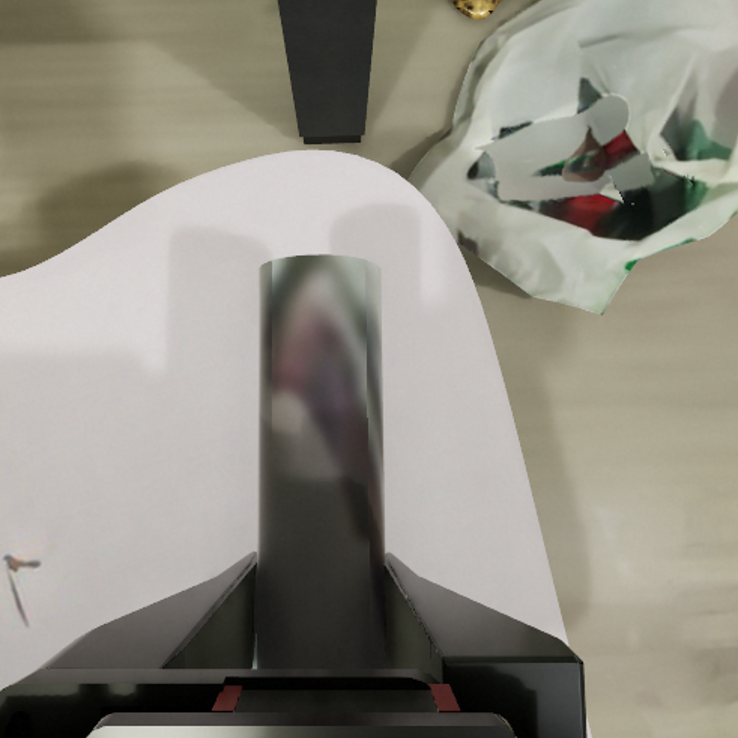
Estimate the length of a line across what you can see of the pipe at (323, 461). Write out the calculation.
Actual span: about 3.2 cm
Endpoints: (257, 461), (384, 461)
Apparent span = 384 - 257 = 127 px
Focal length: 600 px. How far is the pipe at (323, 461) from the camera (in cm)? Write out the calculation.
Distance from the camera = focal length * actual span / apparent span = 600 * 3.2 / 127 = 15.1 cm
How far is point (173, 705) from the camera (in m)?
0.079
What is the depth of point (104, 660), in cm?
8.7
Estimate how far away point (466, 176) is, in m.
0.444
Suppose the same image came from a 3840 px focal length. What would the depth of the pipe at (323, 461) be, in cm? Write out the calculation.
Distance from the camera = focal length * actual span / apparent span = 3840 * 3.2 / 127 = 96.8 cm
